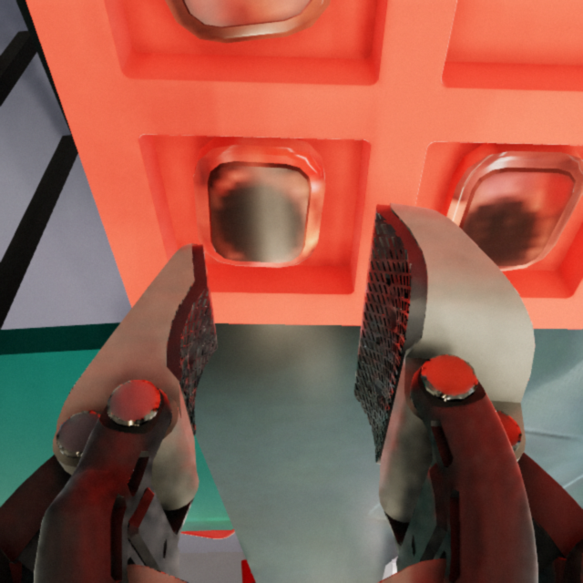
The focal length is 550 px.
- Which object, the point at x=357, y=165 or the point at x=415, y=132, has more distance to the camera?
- The point at x=357, y=165.
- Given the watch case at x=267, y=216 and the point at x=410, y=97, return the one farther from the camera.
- The watch case at x=267, y=216.
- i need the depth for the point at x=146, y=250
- 14.7 cm.
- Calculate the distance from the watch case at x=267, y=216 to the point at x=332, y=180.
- 2.0 cm.
